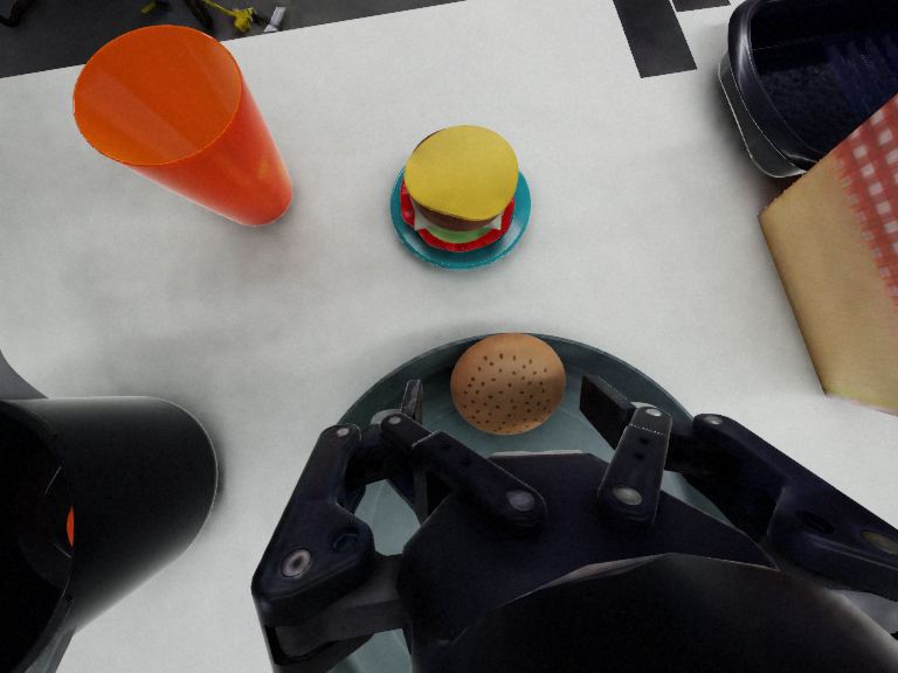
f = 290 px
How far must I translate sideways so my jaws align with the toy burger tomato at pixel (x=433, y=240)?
Left 0.038 m
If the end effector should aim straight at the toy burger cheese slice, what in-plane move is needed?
Left 0.015 m / up 0.112 m
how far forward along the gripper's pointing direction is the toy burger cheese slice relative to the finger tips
0.035 m
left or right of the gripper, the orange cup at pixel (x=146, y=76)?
Left
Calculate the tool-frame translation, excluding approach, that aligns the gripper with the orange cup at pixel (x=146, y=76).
Left 0.191 m / up 0.165 m
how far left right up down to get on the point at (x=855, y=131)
Right 0.193 m / up 0.136 m
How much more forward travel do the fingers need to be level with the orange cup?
0.039 m
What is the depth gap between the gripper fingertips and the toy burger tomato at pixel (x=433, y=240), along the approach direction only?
0.049 m
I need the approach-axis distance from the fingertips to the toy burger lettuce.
0.044 m
